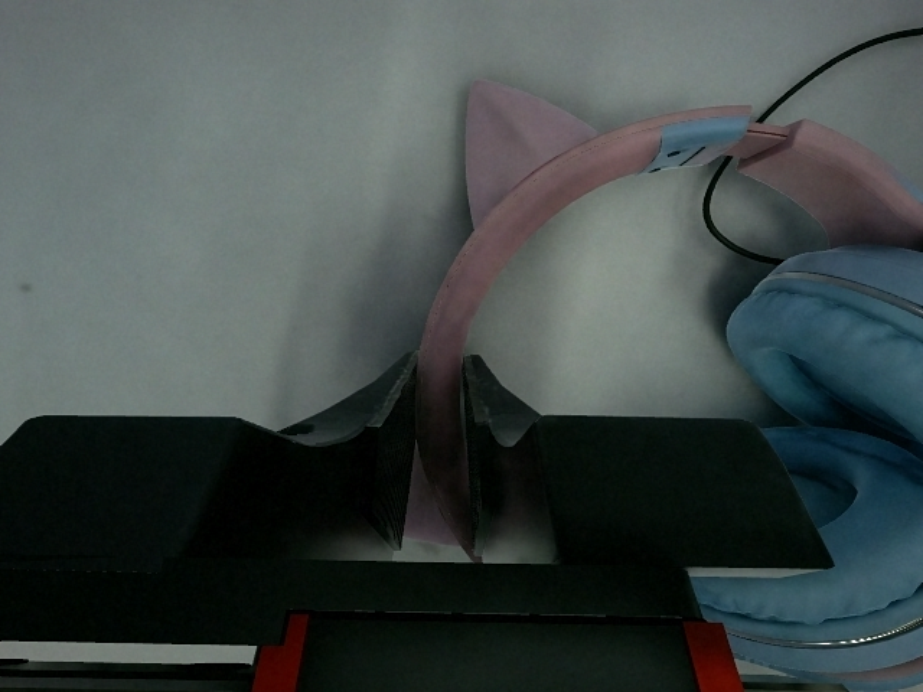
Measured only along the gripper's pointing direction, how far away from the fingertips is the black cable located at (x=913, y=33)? 94 millimetres
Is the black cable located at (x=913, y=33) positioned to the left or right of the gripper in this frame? Right
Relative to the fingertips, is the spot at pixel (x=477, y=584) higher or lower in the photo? Lower
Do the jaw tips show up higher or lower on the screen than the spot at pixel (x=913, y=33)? Lower
